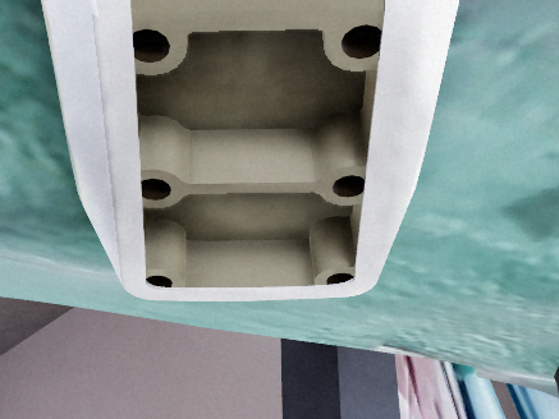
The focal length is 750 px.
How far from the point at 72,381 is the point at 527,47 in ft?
6.212

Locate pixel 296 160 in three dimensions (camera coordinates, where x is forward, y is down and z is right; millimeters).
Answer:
(85, -6, 2)

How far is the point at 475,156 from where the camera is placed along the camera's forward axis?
0.115 metres

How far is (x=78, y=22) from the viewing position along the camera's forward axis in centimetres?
6.9

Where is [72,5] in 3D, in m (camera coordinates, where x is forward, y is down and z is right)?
(0.068, -0.019, -0.019)

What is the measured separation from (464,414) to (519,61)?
72.5 centimetres

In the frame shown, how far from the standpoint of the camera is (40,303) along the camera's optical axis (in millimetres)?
1960

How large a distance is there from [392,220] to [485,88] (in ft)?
0.077

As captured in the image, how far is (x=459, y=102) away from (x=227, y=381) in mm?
1289

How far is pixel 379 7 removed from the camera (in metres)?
0.065

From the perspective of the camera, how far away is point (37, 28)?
0.294ft

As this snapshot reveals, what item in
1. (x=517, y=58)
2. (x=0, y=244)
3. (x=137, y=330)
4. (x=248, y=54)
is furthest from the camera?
(x=137, y=330)

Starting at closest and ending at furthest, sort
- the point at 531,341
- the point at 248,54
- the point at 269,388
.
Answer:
1. the point at 248,54
2. the point at 531,341
3. the point at 269,388

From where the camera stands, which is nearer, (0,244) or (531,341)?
(0,244)

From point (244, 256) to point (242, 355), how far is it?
1.258 meters

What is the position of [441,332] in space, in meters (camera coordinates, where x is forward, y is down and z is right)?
(0.187, 0.030, 0.039)

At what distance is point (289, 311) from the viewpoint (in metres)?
0.176

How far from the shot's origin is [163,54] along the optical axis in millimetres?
69

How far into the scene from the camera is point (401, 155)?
3.26 inches

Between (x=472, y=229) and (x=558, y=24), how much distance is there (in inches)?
1.87

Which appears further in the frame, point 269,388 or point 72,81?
point 269,388

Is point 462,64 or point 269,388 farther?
point 269,388

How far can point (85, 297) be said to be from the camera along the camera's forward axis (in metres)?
0.167
